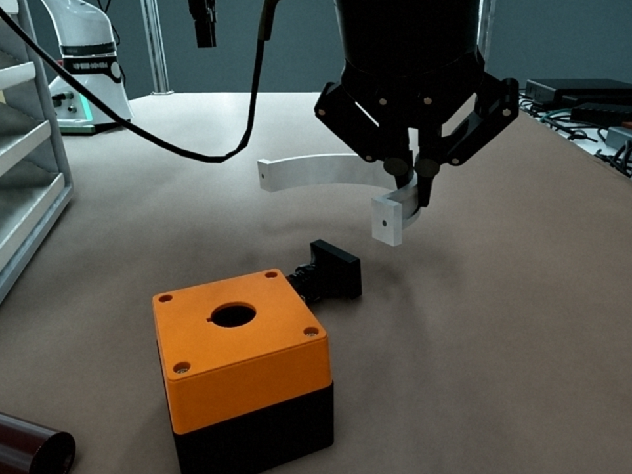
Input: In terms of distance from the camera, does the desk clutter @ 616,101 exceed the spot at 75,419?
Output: yes
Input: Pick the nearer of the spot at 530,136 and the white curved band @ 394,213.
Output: the white curved band @ 394,213
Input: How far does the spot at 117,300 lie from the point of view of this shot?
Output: about 365 mm
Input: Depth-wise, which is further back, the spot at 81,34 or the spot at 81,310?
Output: the spot at 81,34
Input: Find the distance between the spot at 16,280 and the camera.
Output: about 398 mm
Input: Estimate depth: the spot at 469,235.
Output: about 466 mm
